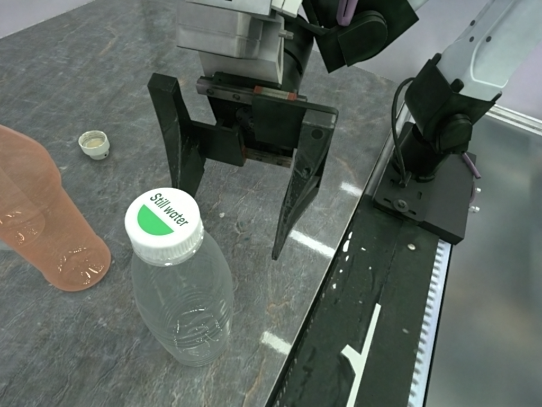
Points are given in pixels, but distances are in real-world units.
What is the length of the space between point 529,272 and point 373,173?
23.8 centimetres

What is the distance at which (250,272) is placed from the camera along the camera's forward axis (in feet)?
1.174

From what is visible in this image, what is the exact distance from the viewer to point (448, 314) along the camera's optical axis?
1.167 ft

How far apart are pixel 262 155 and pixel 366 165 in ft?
0.815

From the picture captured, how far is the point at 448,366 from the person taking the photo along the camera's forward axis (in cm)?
32.2

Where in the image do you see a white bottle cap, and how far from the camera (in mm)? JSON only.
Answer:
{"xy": [160, 228], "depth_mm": 128}

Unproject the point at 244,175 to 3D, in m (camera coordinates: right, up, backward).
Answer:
(-0.038, 0.040, -0.441)

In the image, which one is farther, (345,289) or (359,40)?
(345,289)

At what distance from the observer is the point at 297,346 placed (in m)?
0.326

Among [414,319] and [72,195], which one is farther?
[72,195]

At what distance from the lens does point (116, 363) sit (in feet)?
0.951

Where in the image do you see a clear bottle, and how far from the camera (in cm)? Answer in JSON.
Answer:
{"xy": [184, 307], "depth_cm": 16.2}

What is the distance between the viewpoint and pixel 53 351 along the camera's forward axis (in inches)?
11.41

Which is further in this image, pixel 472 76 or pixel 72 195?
pixel 72 195

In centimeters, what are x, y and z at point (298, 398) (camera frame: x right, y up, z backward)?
(2.6, -18.5, -29.1)

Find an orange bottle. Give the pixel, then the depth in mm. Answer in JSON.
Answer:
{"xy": [34, 208], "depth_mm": 210}

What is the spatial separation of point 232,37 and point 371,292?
310mm

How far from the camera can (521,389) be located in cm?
31.8

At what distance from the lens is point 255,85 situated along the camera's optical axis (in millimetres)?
217

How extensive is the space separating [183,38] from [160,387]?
29.0cm
